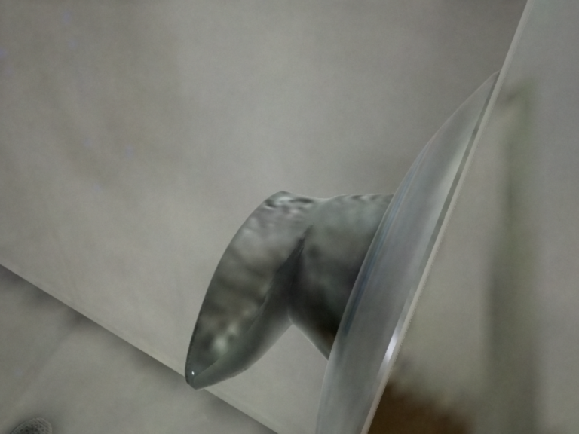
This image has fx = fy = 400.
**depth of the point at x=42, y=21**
Around 727mm.

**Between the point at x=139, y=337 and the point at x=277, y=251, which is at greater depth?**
Probably the point at x=139, y=337.

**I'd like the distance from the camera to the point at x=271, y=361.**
Roughly 949mm from the viewpoint.

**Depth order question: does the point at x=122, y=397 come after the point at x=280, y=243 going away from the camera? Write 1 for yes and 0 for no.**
1

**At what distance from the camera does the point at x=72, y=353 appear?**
It's roughly 1259mm from the lens.

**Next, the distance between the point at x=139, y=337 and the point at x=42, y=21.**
It comes to 911mm.

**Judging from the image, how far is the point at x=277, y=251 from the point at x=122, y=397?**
Approximately 1226mm.

